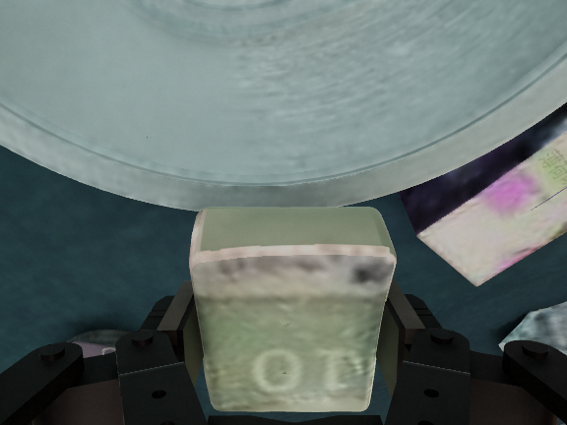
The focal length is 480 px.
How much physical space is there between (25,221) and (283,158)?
0.188 m

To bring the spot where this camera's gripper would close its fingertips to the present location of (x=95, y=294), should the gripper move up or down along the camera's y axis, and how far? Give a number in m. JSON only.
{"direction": "down", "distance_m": 0.023}

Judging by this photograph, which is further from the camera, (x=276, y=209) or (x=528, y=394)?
(x=276, y=209)

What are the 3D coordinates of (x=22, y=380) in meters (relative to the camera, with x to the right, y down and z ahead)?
(-0.052, 0.033, 0.095)

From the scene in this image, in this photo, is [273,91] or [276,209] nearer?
[276,209]

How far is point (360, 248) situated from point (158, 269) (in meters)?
0.210

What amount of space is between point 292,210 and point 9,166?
0.193m

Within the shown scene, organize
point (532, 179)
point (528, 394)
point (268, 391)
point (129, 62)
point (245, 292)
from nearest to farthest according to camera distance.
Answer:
1. point (528, 394)
2. point (245, 292)
3. point (268, 391)
4. point (129, 62)
5. point (532, 179)

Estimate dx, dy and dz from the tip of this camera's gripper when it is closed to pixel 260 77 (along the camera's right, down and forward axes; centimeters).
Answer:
(-1.1, -8.8, 4.6)

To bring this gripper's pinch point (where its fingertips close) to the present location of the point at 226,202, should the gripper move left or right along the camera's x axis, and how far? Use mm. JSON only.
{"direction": "left", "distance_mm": 22}

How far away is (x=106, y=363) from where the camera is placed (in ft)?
0.362

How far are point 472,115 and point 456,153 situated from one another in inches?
0.51

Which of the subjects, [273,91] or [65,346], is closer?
[65,346]

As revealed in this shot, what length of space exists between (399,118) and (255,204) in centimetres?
5.9

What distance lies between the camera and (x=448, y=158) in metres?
0.161

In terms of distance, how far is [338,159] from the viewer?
16.8 centimetres

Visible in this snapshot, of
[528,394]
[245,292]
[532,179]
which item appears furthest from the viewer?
[532,179]

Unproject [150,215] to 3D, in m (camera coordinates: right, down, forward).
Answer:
(-0.078, 0.002, 0.280)

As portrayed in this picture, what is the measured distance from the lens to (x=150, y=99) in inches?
7.13

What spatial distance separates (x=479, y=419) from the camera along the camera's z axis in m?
0.106

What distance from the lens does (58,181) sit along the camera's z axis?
263 millimetres

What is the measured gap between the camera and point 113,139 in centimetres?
16.2

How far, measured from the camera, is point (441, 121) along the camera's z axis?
0.160m

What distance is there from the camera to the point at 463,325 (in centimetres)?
34.9

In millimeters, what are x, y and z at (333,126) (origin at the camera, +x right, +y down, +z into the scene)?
(18, -32, 177)

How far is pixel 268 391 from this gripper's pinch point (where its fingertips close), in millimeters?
28

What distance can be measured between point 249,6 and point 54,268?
0.671 ft
